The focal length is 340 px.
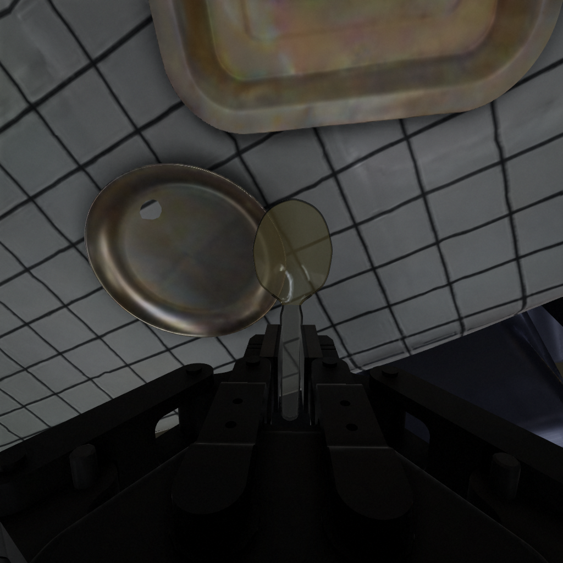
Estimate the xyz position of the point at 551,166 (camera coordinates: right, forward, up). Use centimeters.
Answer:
(16.5, 20.8, 7.0)

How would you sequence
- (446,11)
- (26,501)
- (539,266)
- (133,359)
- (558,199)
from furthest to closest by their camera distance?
(133,359), (539,266), (558,199), (446,11), (26,501)

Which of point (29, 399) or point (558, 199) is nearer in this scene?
point (558, 199)

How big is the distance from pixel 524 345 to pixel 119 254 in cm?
44.7

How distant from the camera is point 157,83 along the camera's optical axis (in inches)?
7.46

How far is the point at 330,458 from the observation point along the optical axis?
6.1 centimetres

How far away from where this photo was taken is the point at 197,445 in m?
0.064

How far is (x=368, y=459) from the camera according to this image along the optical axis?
0.060 metres

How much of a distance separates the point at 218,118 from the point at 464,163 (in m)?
0.150

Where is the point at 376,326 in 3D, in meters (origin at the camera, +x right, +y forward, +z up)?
(0.079, 0.281, -0.037)

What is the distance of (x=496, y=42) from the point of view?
16.9 cm

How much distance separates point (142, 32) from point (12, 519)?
20.8 cm

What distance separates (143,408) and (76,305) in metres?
0.232

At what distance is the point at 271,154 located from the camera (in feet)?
0.686

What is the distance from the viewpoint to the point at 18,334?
0.299m

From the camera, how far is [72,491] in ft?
0.236

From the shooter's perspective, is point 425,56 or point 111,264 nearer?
point 425,56
